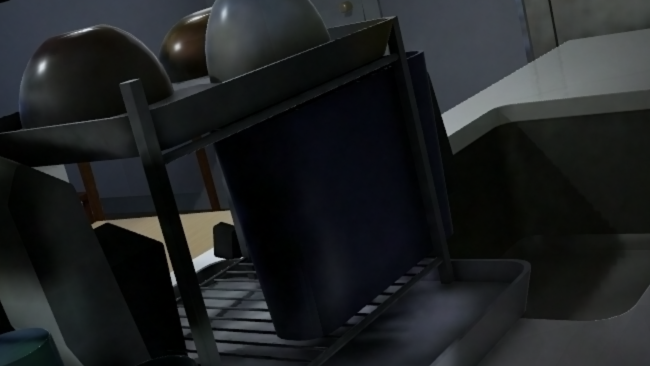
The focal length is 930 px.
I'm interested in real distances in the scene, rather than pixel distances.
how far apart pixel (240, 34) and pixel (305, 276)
Approximately 7 in
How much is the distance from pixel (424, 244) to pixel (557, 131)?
Approximately 31 in
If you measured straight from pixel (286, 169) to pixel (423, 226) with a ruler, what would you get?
Approximately 7 in
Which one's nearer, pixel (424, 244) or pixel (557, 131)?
Pixel (424, 244)
